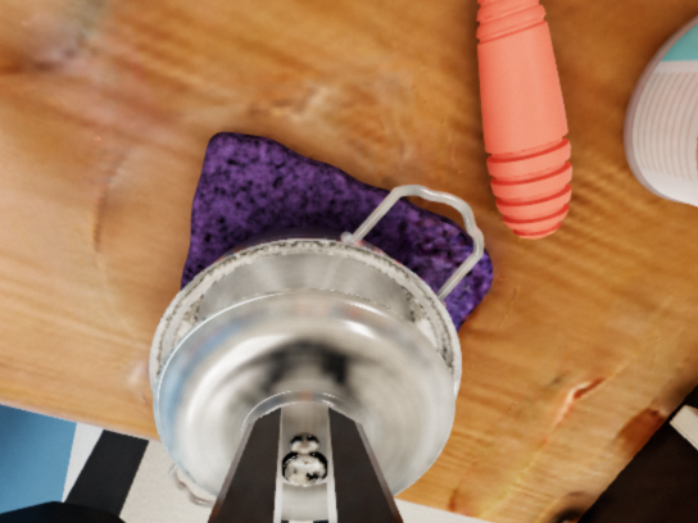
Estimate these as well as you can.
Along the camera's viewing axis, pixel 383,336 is 12.1 centimeters out.
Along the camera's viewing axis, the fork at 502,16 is 12.4 centimeters out.
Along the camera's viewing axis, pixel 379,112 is 14.4 centimeters out.
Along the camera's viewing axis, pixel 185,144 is 14.0 centimeters out.
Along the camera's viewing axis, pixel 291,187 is 14.5 centimeters out.
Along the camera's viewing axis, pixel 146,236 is 15.1 centimeters out.
